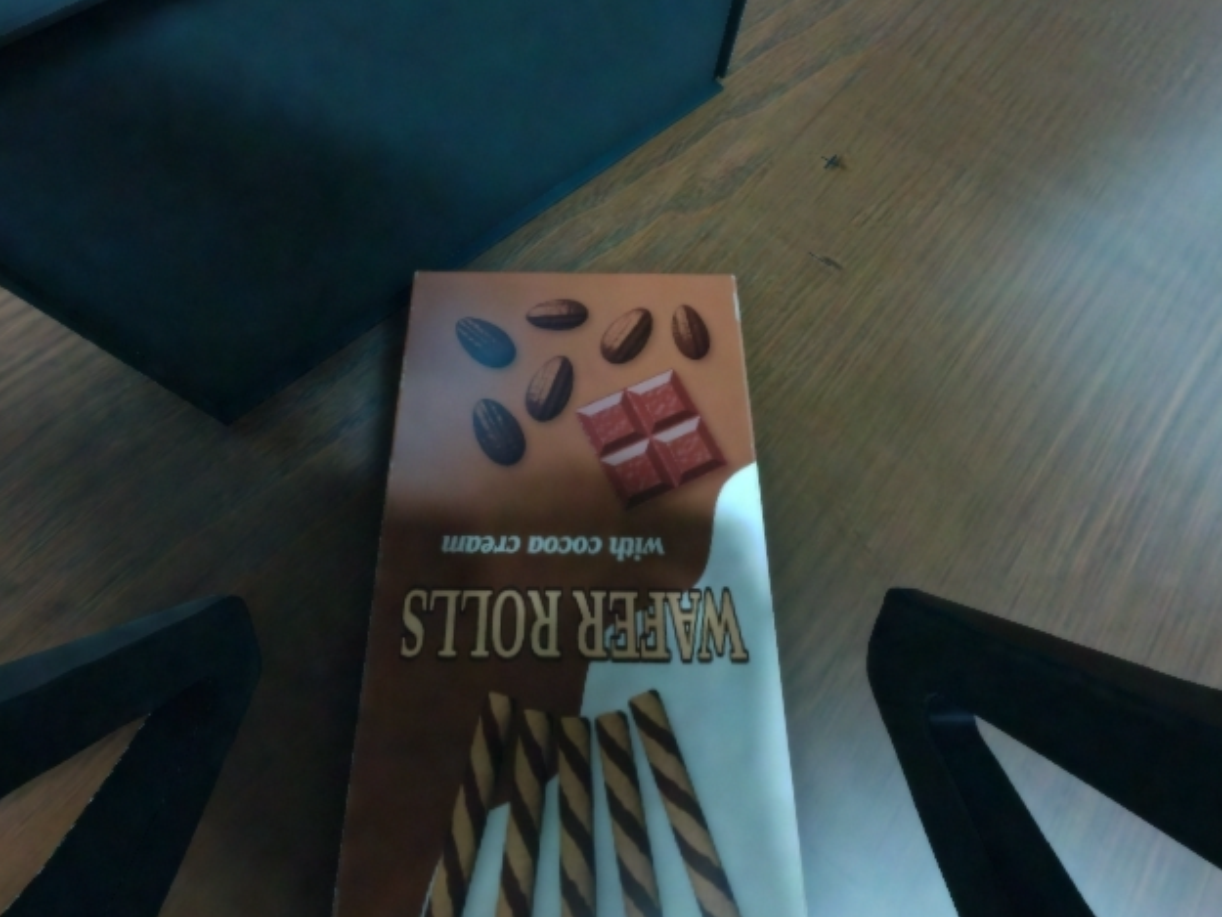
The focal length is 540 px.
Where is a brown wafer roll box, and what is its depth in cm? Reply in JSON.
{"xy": [611, 822], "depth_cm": 8.7}
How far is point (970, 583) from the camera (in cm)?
12.3
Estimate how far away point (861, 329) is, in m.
0.15
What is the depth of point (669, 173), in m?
0.17
